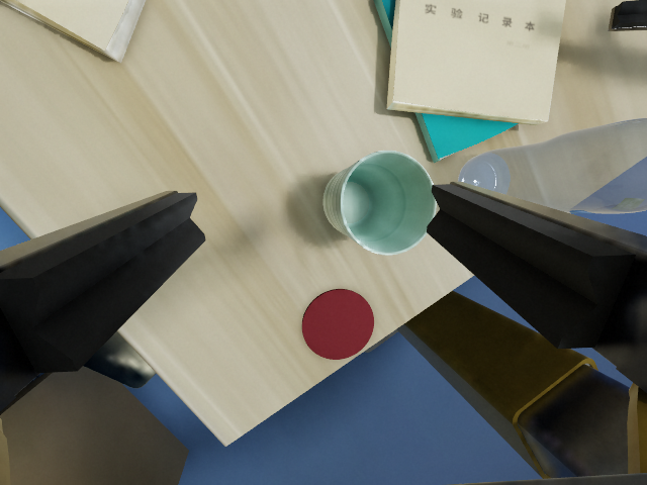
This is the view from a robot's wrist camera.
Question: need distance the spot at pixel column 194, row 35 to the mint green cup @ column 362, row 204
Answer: Approx. 23.9 centimetres

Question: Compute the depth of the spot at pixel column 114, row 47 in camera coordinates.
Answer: Approx. 24.6 centimetres

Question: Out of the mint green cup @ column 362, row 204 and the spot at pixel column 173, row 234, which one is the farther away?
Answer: The mint green cup @ column 362, row 204

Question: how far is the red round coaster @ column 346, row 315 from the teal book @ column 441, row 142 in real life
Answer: Approx. 23.3 centimetres

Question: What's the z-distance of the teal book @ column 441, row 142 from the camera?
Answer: Approx. 31.6 centimetres

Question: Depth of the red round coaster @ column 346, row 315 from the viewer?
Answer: Approx. 34.0 centimetres

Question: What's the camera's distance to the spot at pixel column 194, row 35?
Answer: Approx. 26.8 centimetres

